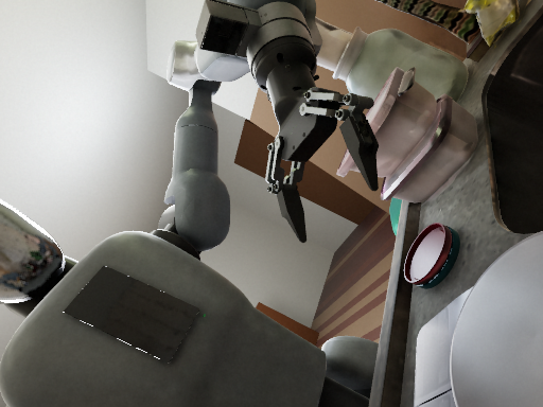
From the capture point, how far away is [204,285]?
444mm

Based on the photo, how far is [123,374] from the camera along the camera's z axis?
1.181 ft

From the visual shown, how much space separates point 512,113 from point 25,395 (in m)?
0.759

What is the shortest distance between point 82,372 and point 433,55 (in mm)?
703

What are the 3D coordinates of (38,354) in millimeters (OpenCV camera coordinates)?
(-259, 168, 365)

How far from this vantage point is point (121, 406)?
35.0 cm

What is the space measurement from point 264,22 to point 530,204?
1.213 ft

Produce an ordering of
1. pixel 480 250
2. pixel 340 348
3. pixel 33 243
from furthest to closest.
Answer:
1. pixel 340 348
2. pixel 33 243
3. pixel 480 250

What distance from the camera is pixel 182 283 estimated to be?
1.433ft

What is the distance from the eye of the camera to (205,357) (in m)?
0.385

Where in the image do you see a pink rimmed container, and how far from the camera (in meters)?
[456,138], 0.433 meters

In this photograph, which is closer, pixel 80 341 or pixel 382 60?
pixel 80 341

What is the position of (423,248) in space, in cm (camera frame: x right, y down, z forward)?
(19.4, 5.7, 41.7)

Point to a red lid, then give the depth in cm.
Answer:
[431, 248], 39.9 cm

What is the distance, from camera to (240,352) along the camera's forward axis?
16.08 inches

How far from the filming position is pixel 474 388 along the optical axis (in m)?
0.209

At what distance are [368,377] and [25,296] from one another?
48.9 centimetres

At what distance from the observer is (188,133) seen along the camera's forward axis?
63.3 centimetres

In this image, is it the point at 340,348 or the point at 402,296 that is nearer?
the point at 402,296
